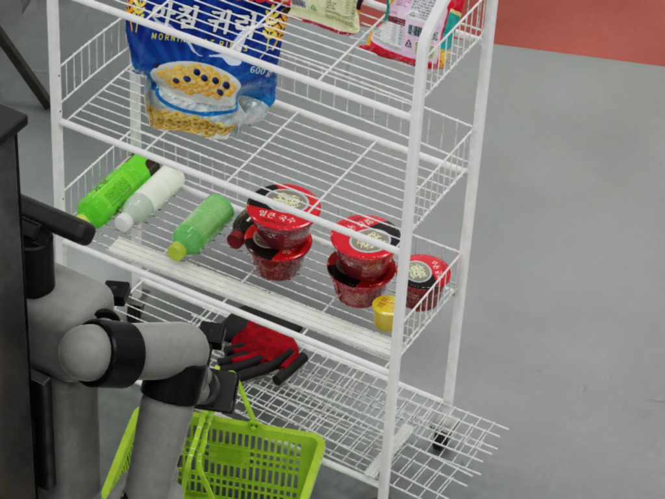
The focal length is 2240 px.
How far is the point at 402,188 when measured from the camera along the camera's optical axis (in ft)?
15.91

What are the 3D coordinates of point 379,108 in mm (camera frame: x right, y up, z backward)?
(74, 221, -3516)

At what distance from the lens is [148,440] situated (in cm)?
326.4

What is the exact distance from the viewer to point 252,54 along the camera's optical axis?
382.4 centimetres

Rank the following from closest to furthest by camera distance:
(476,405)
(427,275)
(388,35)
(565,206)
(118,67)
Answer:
(388,35)
(427,275)
(476,405)
(565,206)
(118,67)

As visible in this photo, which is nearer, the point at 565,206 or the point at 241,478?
the point at 241,478

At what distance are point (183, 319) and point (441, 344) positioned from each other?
51.7 centimetres

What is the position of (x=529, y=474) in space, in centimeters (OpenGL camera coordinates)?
(36.8, -42.0, -418.9)

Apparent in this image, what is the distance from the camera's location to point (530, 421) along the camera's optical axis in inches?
169.33

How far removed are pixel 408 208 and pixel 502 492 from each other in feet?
2.56

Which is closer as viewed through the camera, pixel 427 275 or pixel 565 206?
pixel 427 275

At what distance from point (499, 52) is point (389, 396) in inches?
63.30

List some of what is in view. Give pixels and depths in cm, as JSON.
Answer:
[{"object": "light green bottle", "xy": [206, 220], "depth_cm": 404.0}, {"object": "white strip", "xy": [208, 277], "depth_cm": 399.5}, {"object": "snack rack", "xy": [398, 325], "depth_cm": 375.3}, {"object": "green basket", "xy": [308, 471], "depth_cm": 401.4}]

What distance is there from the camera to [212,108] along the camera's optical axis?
3.87 meters

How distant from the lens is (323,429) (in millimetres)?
4260

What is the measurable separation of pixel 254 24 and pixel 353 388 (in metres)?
0.75

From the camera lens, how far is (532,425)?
4293mm

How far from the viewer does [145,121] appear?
16.391 feet
